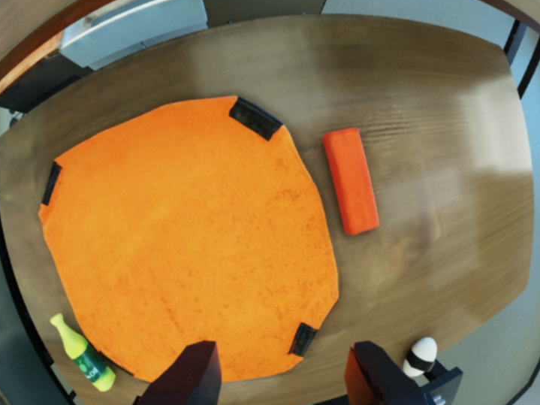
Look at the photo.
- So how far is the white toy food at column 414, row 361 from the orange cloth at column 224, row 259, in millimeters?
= 240
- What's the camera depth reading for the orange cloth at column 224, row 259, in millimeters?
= 200
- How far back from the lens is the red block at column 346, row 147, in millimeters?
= 185
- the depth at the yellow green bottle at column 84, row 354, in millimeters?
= 177
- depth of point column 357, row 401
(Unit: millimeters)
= 62
